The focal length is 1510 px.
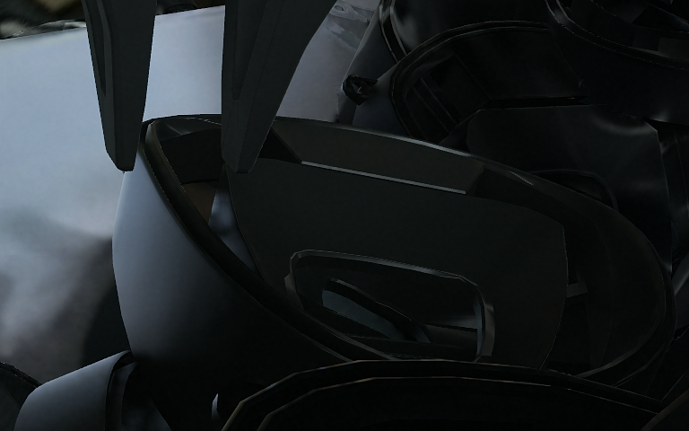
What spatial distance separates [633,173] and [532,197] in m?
0.142

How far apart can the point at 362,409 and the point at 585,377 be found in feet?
0.433

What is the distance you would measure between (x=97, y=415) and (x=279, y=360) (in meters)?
0.037

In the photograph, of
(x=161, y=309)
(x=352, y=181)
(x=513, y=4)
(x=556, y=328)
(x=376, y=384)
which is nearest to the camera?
(x=376, y=384)

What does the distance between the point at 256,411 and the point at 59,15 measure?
3.934 ft

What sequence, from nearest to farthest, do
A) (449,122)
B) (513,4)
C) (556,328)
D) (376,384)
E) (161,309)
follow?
(376,384), (161,309), (556,328), (449,122), (513,4)

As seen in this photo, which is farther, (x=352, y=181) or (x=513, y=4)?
(x=513, y=4)

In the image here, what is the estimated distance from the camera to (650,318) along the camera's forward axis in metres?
0.326

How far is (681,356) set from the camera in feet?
1.507

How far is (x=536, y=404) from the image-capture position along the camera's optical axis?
181mm

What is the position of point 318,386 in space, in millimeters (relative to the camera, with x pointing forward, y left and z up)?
(173, 3, -20)

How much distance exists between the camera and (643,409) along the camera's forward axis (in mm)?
190

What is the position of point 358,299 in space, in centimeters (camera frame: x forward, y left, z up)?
(43.7, -0.4, -2.4)

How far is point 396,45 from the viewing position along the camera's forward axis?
1.736 feet

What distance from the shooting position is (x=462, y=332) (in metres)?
0.441

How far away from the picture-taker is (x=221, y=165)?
39.5 centimetres

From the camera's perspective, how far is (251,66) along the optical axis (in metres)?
0.315

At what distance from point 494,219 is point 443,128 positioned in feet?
0.435

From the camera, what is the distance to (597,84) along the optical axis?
1.755 ft

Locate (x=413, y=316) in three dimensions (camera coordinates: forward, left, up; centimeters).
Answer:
(44.1, -2.0, -3.0)

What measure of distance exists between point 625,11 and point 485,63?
4.02 inches

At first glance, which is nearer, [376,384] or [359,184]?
[376,384]

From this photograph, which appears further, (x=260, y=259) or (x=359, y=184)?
(x=359, y=184)
